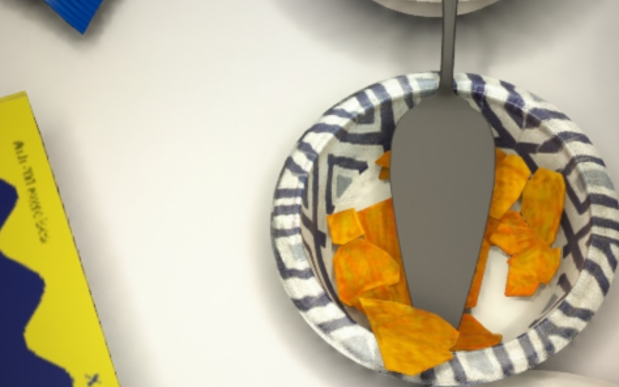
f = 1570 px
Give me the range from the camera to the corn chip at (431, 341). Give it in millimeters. 653 mm
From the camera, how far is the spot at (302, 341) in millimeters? 695 mm
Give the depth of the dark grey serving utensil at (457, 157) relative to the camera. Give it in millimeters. 702 mm
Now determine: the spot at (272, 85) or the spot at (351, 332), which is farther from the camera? The spot at (272, 85)
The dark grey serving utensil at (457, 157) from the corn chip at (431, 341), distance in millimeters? 93 mm
